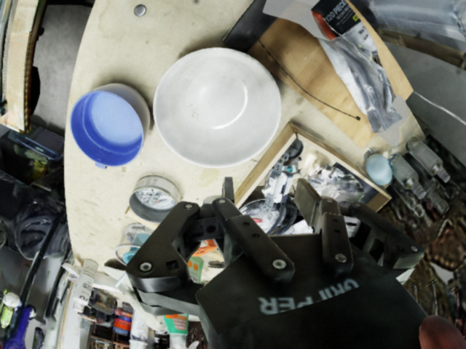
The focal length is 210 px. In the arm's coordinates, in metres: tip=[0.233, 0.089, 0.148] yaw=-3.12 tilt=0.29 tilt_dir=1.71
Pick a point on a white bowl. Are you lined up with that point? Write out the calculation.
White bowl: pixel (192, 111)
Going straight down, the gripper lands at: (246, 118)
Error right in the image ≈ -0.071 m
Error up in the image ≈ 0.007 m
Image right, in the arm's axes = (cos(yaw), sin(yaw)) = (cos(-3.12), sin(-3.12)) = (-1.000, -0.022)
Image up, in the arm's axes = (-sin(yaw), cos(yaw)) = (0.022, -1.000)
Move = error right * image right + error up * image up = -0.071 * (-1.000, -0.022) + 0.007 * (0.022, -1.000) = (0.071, -0.005) m
Target = tip + move = (0.233, 0.089) + (0.071, -0.005) = (0.304, 0.084) m
Distance to move = sqrt(0.071^2 + (-0.005)^2) = 0.071 m
Lined up (within 0.02 m)? 0.071 >= 0.02, so no
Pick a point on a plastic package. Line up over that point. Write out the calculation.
Plastic package: pixel (344, 56)
Going straight down, the gripper lands at: (246, 118)
Error right in the image ≈ 0.102 m
Error up in the image ≈ 0.103 m
Image right, in the arm's axes = (cos(yaw), sin(yaw)) = (cos(-3.12), sin(-3.12)) = (-1.000, -0.022)
Image up, in the arm's axes = (-sin(yaw), cos(yaw)) = (0.022, -1.000)
Move = error right * image right + error up * image up = 0.102 * (-1.000, -0.022) + 0.103 * (0.022, -1.000) = (-0.100, -0.105) m
Target = tip + move = (0.233, 0.089) + (-0.100, -0.105) = (0.133, -0.016) m
Distance to move = sqrt((-0.100)^2 + (-0.105)^2) = 0.145 m
Lined up before moving (within 0.02 m)? 0.145 >= 0.02, so no
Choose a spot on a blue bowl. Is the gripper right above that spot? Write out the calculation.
Blue bowl: pixel (119, 109)
Going straight down, the gripper lands at: (246, 118)
Error right in the image ≈ -0.174 m
Error up in the image ≈ 0.015 m
Image right, in the arm's axes = (cos(yaw), sin(yaw)) = (cos(-3.12), sin(-3.12)) = (-1.000, -0.022)
Image up, in the arm's axes = (-sin(yaw), cos(yaw)) = (0.022, -1.000)
Move = error right * image right + error up * image up = -0.174 * (-1.000, -0.022) + 0.015 * (0.022, -1.000) = (0.174, -0.011) m
Target = tip + move = (0.233, 0.089) + (0.174, -0.011) = (0.407, 0.078) m
Distance to move = sqrt(0.174^2 + (-0.011)^2) = 0.174 m
Lined up (within 0.02 m)? 0.174 >= 0.02, so no
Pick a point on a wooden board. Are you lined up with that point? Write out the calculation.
Wooden board: pixel (301, 45)
Going straight down, the gripper lands at: (246, 118)
Error right in the image ≈ 0.054 m
Error up in the image ≈ 0.104 m
Image right, in the arm's axes = (cos(yaw), sin(yaw)) = (cos(-3.12), sin(-3.12)) = (-1.000, -0.022)
Image up, in the arm's axes = (-sin(yaw), cos(yaw)) = (0.022, -1.000)
Move = error right * image right + error up * image up = 0.054 * (-1.000, -0.022) + 0.104 * (0.022, -1.000) = (-0.052, -0.105) m
Target = tip + move = (0.233, 0.089) + (-0.052, -0.105) = (0.181, -0.016) m
Distance to move = sqrt((-0.052)^2 + (-0.105)^2) = 0.117 m
Lined up (within 0.02 m)? 0.117 >= 0.02, so no
